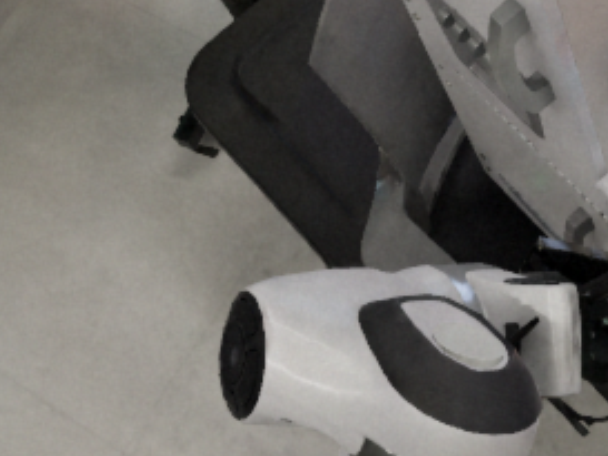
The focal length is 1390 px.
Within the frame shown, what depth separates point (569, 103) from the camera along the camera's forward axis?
3.044 feet

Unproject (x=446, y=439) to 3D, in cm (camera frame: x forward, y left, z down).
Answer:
(67.1, -6.9, 10.3)

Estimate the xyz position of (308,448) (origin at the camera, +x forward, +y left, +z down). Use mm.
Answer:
(1944, -7, 307)

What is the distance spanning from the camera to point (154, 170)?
2188 millimetres

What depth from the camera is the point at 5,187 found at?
2.257m

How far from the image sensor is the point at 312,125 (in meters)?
1.826

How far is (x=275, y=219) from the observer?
209.4 cm

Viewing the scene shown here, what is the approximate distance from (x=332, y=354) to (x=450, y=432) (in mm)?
78

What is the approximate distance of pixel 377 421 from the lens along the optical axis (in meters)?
0.688

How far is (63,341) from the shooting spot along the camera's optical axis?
2.122 metres

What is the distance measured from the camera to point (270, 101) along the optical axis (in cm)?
185.7

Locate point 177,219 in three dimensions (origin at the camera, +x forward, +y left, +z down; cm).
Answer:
(214.4, 19.2, -1.4)

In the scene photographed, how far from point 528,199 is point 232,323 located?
26.22 inches

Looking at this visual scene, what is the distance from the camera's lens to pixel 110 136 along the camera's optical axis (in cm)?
223.6
